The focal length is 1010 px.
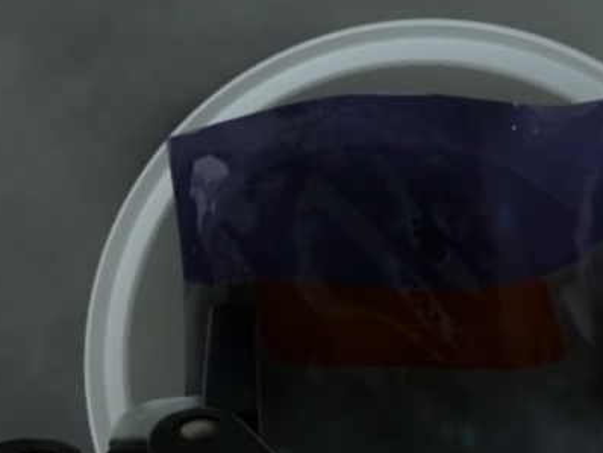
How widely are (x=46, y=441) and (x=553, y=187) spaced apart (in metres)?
0.09

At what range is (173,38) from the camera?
7.30 inches

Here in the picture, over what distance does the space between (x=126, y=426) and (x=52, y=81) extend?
82 millimetres

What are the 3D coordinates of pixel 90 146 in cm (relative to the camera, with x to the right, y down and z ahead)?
(-3.9, -1.5, 18.3)

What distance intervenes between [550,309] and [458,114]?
3.3cm

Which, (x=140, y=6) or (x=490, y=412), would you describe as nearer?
(x=490, y=412)

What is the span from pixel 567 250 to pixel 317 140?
0.04m

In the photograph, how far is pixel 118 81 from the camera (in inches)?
7.27

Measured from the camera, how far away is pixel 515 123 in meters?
0.16

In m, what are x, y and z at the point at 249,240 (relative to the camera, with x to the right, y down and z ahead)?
(-0.008, 0.002, 0.162)

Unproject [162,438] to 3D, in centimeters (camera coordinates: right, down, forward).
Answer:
(-1.6, 2.4, 11.4)

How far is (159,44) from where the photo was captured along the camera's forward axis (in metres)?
0.18

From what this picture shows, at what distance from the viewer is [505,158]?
0.16m

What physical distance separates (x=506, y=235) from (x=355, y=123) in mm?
29

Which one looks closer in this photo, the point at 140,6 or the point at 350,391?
the point at 350,391

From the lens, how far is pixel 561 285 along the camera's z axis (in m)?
0.16

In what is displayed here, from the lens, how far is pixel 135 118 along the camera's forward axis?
18.4 centimetres

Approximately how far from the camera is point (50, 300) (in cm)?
18.0

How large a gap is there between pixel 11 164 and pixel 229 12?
49 millimetres

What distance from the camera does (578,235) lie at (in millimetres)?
162

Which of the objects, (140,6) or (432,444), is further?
(140,6)
